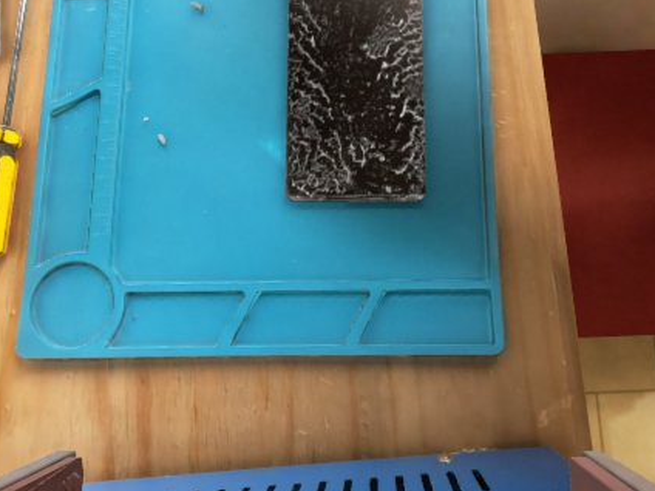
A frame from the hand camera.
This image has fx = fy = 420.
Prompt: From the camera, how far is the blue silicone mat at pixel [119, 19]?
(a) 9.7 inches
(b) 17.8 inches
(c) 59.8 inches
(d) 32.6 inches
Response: (a)

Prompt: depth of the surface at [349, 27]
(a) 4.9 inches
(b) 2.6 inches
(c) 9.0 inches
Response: (c)

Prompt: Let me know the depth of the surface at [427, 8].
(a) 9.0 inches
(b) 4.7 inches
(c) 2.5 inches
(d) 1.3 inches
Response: (a)

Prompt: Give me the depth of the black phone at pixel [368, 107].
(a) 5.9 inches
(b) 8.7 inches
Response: (b)

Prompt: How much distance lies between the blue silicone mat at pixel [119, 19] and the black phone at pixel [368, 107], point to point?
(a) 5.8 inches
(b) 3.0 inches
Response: (a)

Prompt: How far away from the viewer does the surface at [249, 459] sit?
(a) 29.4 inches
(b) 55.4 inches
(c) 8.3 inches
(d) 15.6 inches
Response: (c)

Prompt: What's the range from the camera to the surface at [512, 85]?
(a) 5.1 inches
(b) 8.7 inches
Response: (b)

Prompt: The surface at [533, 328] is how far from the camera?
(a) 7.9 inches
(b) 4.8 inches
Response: (a)

